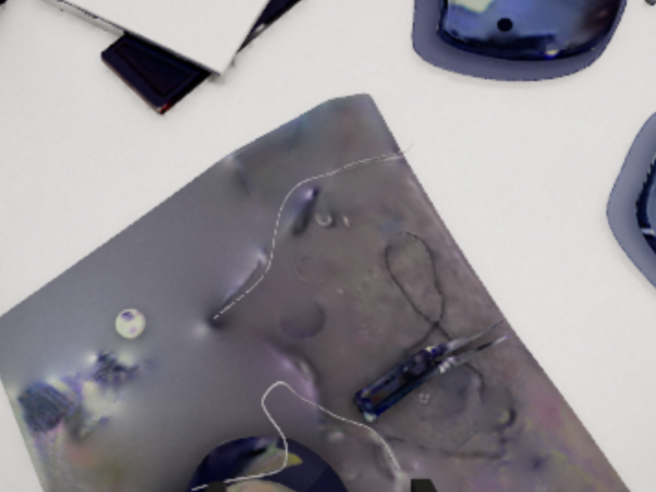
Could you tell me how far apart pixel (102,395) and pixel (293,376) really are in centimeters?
13.0
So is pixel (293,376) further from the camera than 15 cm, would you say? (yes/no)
yes
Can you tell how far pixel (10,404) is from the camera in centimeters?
25.4
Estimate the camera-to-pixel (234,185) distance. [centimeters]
34.7
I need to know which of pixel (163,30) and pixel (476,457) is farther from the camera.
pixel (163,30)
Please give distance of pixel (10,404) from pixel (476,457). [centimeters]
31.0
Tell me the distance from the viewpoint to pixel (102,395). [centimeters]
26.5
